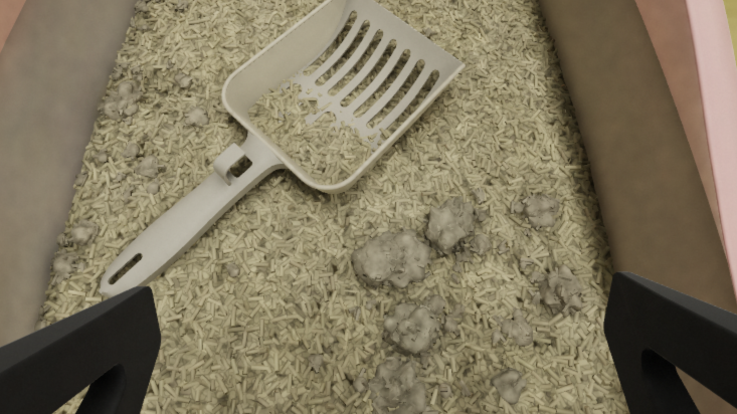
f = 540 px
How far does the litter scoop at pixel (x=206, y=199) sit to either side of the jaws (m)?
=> Should be 0.090 m left.
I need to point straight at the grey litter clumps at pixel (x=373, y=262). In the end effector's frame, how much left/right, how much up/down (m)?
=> Shift 0.003 m left and 0.084 m down.
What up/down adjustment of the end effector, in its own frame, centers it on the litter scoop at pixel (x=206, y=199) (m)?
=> Move 0.062 m down.
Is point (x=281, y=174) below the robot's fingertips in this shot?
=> No.
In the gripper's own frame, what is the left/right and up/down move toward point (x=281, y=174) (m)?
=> Move the gripper 0.056 m left and 0.061 m down.
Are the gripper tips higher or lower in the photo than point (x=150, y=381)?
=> In the photo, the gripper tips appear higher than point (x=150, y=381).
